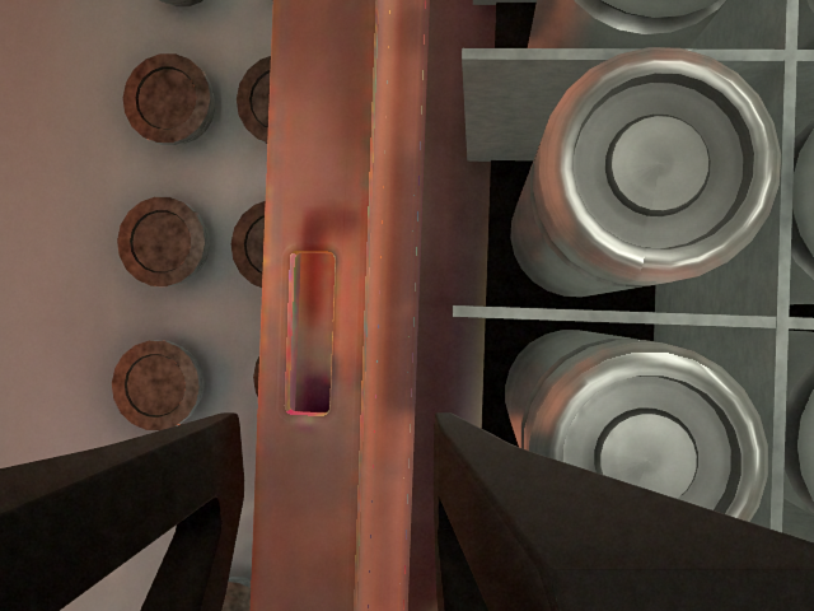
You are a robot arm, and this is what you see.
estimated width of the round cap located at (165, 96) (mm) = 25
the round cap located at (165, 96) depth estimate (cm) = 20
